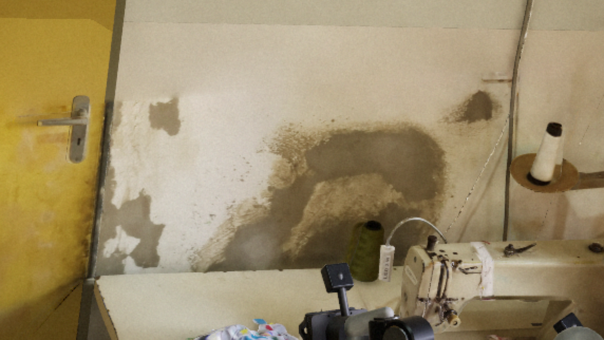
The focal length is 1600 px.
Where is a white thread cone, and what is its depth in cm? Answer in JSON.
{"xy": [545, 153], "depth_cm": 292.6}
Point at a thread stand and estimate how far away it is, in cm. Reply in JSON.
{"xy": [570, 182], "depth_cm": 294.7}
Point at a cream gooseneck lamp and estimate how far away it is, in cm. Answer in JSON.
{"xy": [388, 264], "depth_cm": 271.8}
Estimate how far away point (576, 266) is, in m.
2.737
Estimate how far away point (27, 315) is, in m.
2.870
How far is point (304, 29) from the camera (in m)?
2.808
